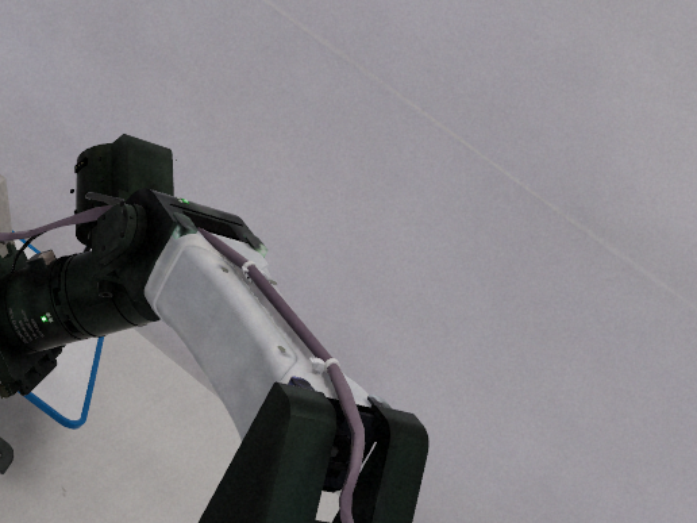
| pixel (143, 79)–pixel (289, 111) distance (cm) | 16 |
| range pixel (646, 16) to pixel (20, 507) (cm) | 66 |
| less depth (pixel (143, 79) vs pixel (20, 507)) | pixel (20, 507) |
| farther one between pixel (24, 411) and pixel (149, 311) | pixel (24, 411) |
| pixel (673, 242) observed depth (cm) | 139 |
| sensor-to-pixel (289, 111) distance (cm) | 149 |
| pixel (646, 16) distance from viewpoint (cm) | 135 |
